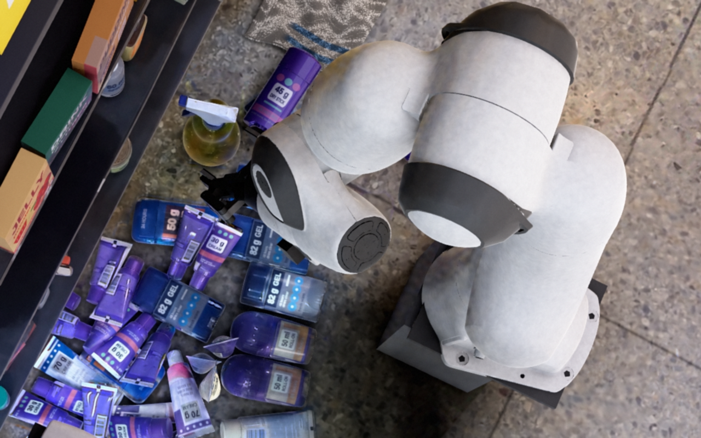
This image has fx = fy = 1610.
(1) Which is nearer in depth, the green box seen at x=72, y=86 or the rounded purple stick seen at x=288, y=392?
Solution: green box
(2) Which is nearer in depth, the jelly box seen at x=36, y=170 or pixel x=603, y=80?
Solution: jelly box seen at x=36, y=170
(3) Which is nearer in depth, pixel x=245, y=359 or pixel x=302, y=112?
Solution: pixel x=302, y=112
